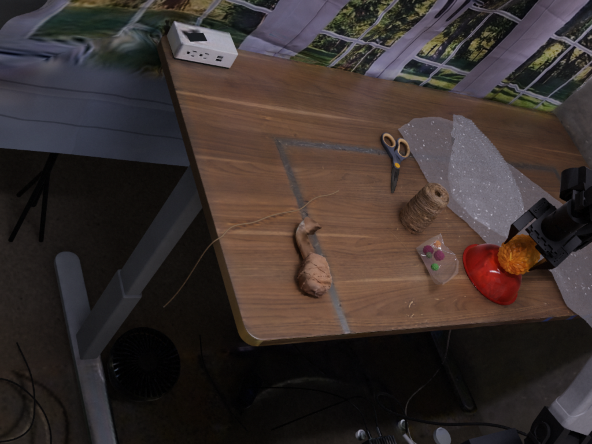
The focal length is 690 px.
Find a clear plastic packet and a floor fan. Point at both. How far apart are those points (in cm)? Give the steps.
Clear plastic packet: at (437, 252), depth ≈ 149.2 cm
Floor fan: at (157, 371), depth ≈ 195.5 cm
Offset across the image ≈ 78.5 cm
Depth offset = 195.5 − 149.2 = 46.3 cm
Straight-line distance = √(offset across the image² + depth offset²) = √(78.5² + 46.3²) = 91.1 cm
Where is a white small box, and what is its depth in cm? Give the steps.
Pixel: (215, 52)
Edge pixels: (167, 38), (237, 52)
Apparent size = √((237 − 167)² + (52 − 38)²) = 71 px
Physical size ≈ 15.3 cm
Depth = focal length × physical size / apparent size = 690 × 15.3 / 71 = 148.7 cm
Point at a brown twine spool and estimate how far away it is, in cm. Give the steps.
Pixel: (425, 215)
Edge pixels: (405, 227), (444, 188)
Apparent size = √((444 − 405)² + (227 − 188)²) = 55 px
Physical size ≈ 12.4 cm
Depth = focal length × physical size / apparent size = 690 × 12.4 / 55 = 155.6 cm
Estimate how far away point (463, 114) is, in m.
2.013
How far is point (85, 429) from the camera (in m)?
1.815
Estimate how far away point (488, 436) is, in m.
1.318
